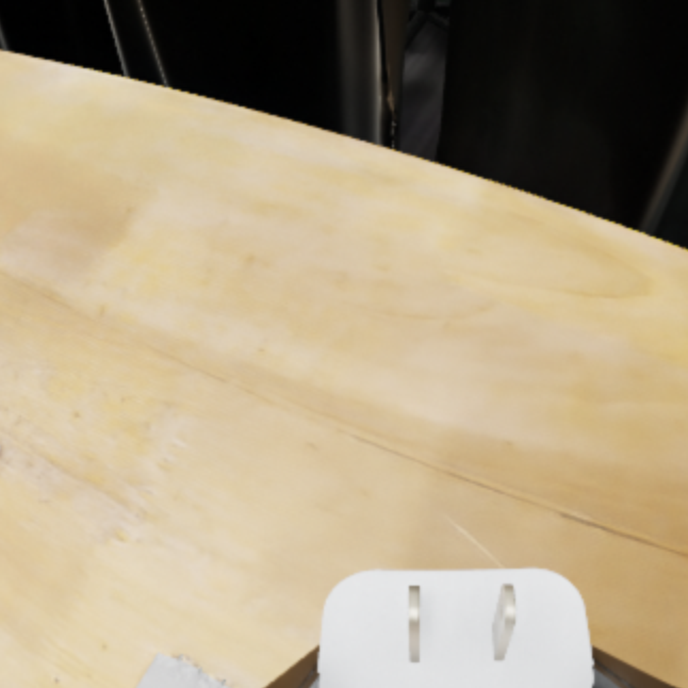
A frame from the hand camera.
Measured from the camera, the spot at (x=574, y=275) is 10 inches away.
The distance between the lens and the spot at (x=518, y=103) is 11 inches.
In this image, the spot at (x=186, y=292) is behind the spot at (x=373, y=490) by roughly 2 inches.
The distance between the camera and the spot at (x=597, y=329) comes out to 10 inches.
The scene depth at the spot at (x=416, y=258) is 11 inches.
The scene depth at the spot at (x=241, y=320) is 10 inches.
